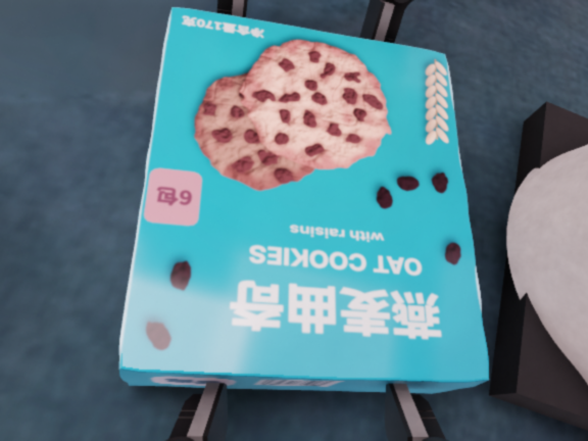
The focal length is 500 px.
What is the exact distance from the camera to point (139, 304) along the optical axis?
0.555 ft

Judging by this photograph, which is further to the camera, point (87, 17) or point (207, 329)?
point (87, 17)

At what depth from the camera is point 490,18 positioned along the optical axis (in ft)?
1.12

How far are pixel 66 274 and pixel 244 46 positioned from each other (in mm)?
128

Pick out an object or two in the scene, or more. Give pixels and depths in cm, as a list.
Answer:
- light blue cookie box (342, 286): 18.6 cm

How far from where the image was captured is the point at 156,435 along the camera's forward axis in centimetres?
20.8

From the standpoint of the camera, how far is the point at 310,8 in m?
0.31

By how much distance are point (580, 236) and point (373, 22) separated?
0.14m

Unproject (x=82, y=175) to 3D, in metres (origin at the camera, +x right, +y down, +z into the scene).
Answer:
(-0.101, -0.022, 0.242)

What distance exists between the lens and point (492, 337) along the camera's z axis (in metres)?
0.26

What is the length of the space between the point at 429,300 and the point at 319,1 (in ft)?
0.70

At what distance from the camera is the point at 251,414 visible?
0.715 ft

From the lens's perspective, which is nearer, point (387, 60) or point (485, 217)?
point (387, 60)

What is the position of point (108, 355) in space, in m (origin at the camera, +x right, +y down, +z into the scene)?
(-0.079, 0.058, 0.215)

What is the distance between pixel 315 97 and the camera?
21.8 cm

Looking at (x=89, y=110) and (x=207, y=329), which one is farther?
(x=89, y=110)

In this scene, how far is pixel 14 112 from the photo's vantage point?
24.7 cm

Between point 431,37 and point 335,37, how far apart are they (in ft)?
0.39
